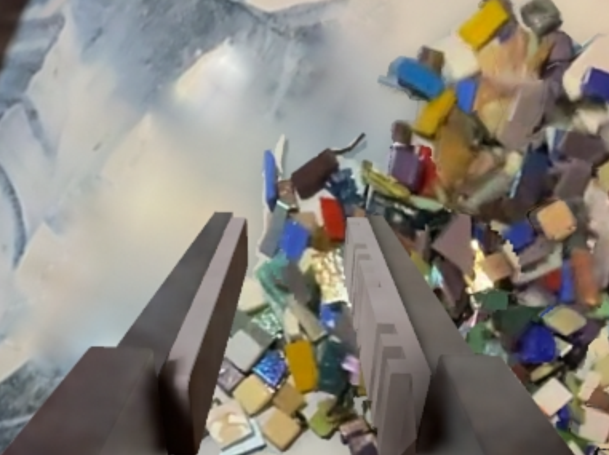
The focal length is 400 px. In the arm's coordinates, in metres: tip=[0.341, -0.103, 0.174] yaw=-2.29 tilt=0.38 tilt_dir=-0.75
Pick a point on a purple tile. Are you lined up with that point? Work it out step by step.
Purple tile: pixel (402, 160)
Spot straight below the gripper: (296, 230)
Offset right in the image ≈ 0.041 m
Offset up in the image ≈ 0.028 m
Image right, in the arm's axes = (cos(yaw), sin(yaw)) = (cos(-2.29), sin(-2.29)) = (-0.659, -0.752)
Image up, in the arm's axes = (-sin(yaw), cos(yaw)) = (0.752, -0.659)
Move = offset right × image right + offset up × image up = 0.041 × (-0.659, -0.752) + 0.028 × (0.752, -0.659) = (-0.006, -0.049) m
Target = tip + move = (0.341, -0.103) + (-0.006, -0.049) = (0.335, -0.152) m
Distance to move = √((-0.006)² + (-0.049)²) = 0.049 m
Lined up (within 0.02 m)? 0.049 ≥ 0.02, so no
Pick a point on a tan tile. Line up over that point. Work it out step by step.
Tan tile: pixel (550, 225)
Spot straight below the gripper: (296, 230)
Offset right in the image ≈ 0.092 m
Offset up in the image ≈ 0.004 m
Image right, in the arm's axes = (cos(yaw), sin(yaw)) = (cos(-2.29), sin(-2.29)) = (-0.659, -0.752)
Image up, in the arm's axes = (-sin(yaw), cos(yaw)) = (0.752, -0.659)
Move = offset right × image right + offset up × image up = 0.092 × (-0.659, -0.752) + 0.004 × (0.752, -0.659) = (-0.058, -0.072) m
Target = tip + move = (0.341, -0.103) + (-0.058, -0.072) = (0.283, -0.175) m
Distance to move = √((-0.058)² + (-0.072)²) = 0.092 m
Lined up already (within 0.02 m)? 0.092 ≥ 0.02, so no
